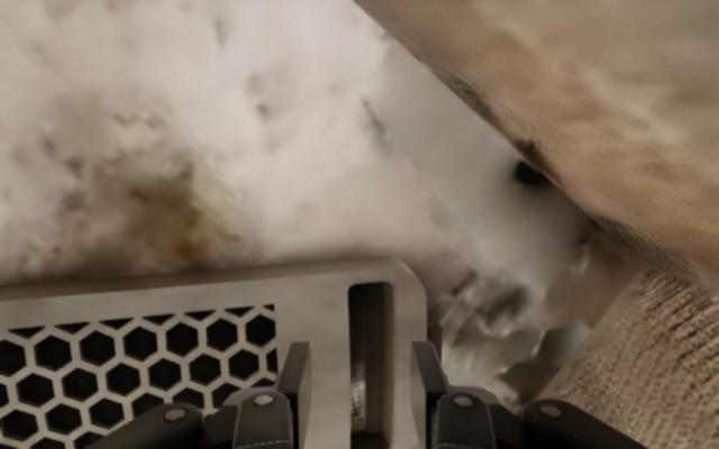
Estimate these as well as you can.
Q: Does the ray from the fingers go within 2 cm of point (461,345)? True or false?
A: False
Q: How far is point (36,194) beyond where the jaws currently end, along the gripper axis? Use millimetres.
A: 26 mm
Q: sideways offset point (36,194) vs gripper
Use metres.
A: Left 0.121 m
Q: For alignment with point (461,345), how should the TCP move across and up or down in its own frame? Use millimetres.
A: Right 50 mm; down 21 mm
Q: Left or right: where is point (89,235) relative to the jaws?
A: Left
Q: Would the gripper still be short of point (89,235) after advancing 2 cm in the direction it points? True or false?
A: True
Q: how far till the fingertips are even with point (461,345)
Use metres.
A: 0.073 m
